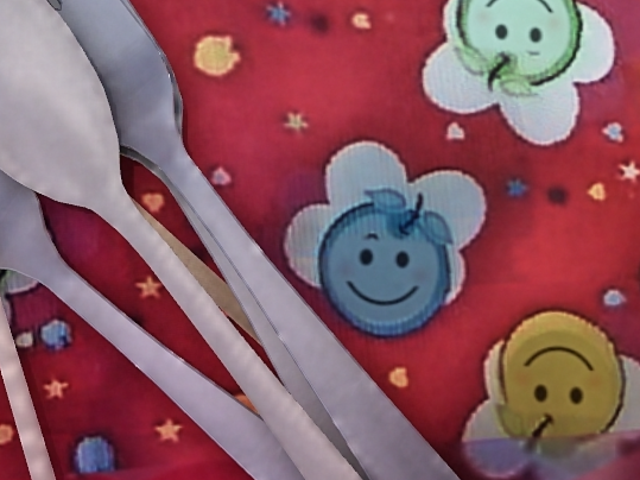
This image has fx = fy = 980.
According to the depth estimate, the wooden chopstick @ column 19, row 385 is 19 centimeters from the camera.
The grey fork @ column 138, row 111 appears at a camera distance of 20 centimeters.
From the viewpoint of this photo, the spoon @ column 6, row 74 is 19 centimeters away.
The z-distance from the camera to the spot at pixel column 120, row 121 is 20 centimeters.
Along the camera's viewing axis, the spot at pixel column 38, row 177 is 20 centimeters out.
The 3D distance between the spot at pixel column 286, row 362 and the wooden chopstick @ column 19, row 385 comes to 5 centimeters.
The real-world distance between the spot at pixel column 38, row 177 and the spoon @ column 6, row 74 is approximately 2 centimeters.
